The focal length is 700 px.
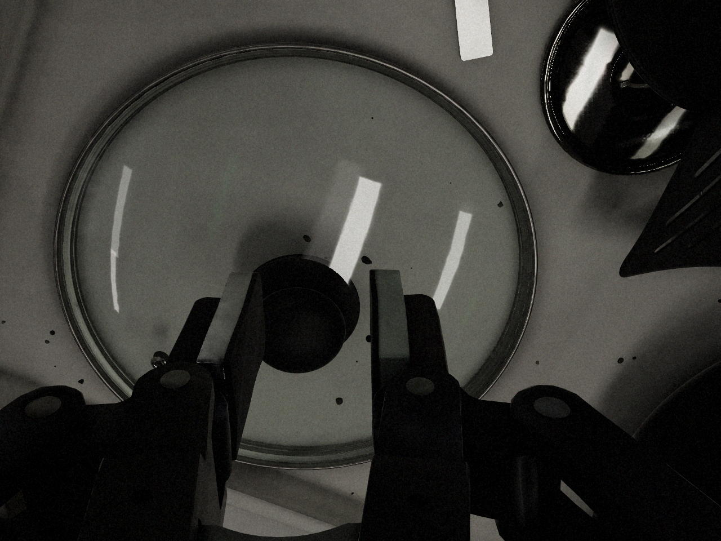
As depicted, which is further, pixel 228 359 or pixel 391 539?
pixel 228 359

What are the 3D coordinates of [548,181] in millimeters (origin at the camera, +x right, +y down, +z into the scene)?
(95, -45, 355)

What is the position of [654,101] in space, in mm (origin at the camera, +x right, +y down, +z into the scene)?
(138, -79, 331)

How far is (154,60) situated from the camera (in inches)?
12.61

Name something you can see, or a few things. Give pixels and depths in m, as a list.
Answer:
- black spatula (672, 203): 0.309 m

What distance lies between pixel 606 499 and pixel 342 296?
25.6 centimetres

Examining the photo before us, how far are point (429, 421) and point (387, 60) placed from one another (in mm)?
251

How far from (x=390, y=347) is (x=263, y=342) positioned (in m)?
0.046

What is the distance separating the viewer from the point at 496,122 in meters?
0.340

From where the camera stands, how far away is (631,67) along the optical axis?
12.74 inches

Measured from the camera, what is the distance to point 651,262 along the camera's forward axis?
0.334m

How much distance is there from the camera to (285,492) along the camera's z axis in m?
0.430

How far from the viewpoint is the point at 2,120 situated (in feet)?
1.081

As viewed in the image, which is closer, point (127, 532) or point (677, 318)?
point (127, 532)

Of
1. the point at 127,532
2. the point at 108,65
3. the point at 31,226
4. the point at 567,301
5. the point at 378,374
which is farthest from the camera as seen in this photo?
the point at 567,301

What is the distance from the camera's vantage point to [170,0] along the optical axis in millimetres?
309

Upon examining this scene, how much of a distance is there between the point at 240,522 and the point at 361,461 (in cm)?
10.5

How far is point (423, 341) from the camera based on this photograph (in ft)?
0.428
